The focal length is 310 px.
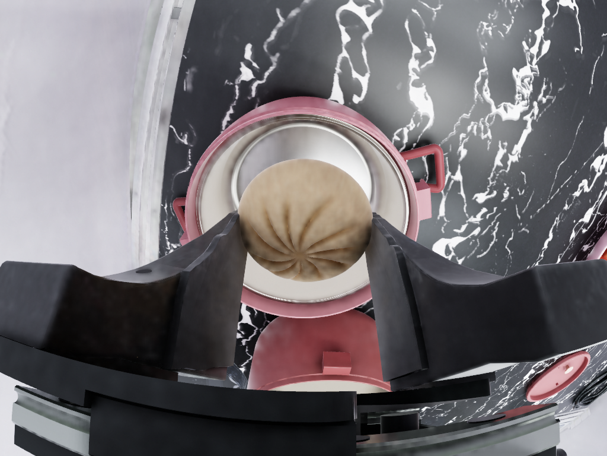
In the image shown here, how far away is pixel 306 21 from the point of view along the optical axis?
0.586 feet

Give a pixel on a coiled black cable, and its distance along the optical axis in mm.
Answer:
(578,398), 468 mm

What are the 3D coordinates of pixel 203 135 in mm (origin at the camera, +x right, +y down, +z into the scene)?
(-75, -69, 220)

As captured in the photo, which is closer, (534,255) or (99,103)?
(99,103)

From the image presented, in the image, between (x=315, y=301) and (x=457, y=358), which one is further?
(x=315, y=301)

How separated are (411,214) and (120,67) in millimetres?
259

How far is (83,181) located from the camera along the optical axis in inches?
8.40

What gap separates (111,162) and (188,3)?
0.158 m

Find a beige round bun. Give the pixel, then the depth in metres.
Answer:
[303,217], 0.115 metres

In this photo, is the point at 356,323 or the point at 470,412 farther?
the point at 470,412

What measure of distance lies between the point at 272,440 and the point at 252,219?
101mm

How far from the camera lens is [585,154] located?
0.692 ft

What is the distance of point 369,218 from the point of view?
126 millimetres

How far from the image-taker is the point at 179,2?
20.6 cm

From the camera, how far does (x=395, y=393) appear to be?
69mm

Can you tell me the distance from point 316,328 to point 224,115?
0.184m

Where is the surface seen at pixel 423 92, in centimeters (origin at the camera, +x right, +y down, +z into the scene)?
(8.6, -9.7, 20.0)

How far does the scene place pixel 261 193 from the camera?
11.9cm

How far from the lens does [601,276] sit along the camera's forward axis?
3.3cm
